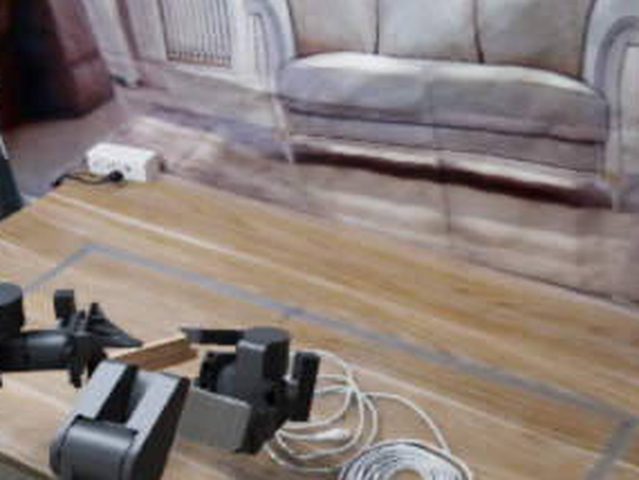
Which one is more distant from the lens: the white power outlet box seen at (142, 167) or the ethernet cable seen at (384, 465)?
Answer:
white power outlet box
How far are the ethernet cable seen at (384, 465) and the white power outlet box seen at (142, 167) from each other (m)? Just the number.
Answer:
0.96
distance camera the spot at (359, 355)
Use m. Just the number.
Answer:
1.73
